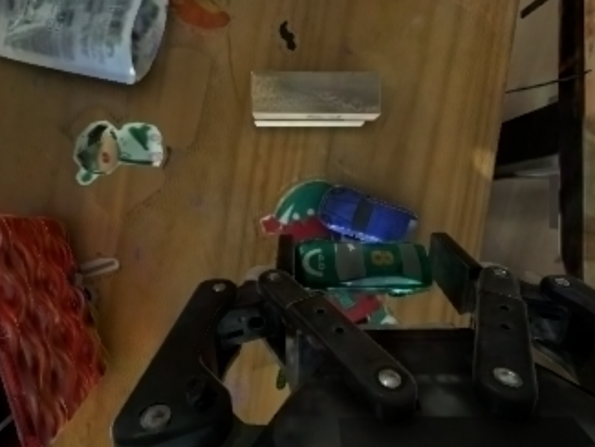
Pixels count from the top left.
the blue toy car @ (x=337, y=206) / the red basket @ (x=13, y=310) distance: 7.3 inches
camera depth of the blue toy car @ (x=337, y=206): 8.8 inches
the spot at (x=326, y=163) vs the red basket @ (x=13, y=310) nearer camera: the red basket @ (x=13, y=310)
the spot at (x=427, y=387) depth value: 3.1 inches
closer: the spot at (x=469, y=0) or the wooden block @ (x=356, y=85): the wooden block @ (x=356, y=85)
